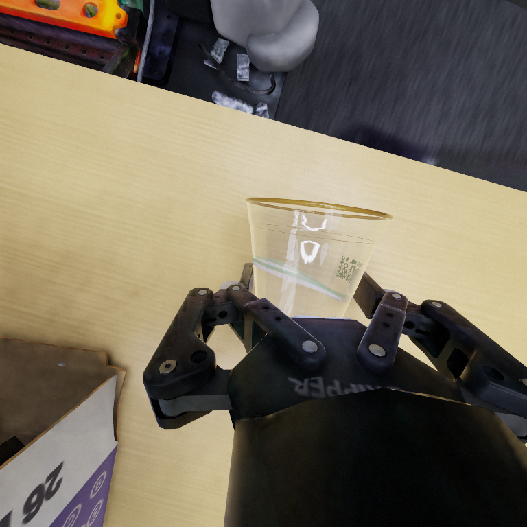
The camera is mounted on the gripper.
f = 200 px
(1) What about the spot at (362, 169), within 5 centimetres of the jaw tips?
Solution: No.
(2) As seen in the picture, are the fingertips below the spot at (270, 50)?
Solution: Yes.
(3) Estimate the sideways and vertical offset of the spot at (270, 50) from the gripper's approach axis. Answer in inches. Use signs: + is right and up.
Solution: [-1.2, 8.7]
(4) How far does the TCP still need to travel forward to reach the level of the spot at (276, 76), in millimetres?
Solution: 221
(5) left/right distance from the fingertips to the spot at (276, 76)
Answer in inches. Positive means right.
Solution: -0.8
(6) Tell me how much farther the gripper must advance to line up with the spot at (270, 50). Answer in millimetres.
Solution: 194
